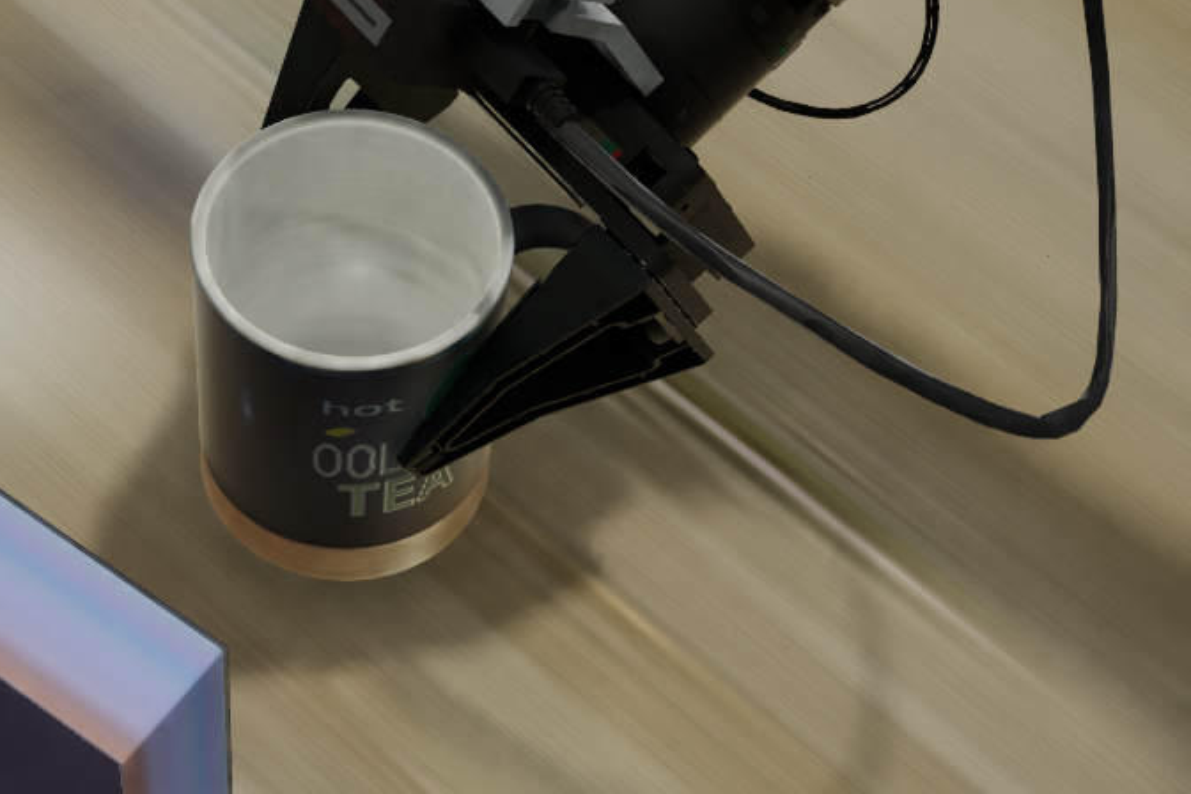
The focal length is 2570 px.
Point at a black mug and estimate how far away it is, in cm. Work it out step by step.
Pixel: (339, 266)
Edge pixels: (255, 553), (430, 127)
Size in the image = √((430 − 255)² + (553 − 127)²) = 461 px
Actual size ≈ 12.5 cm
Distance from the camera = focal length × actual size / size in the image = 2570 × 12.5 / 461 = 69.7 cm
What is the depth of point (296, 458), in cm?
63.8
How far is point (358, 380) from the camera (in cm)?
60.6
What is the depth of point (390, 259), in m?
0.689
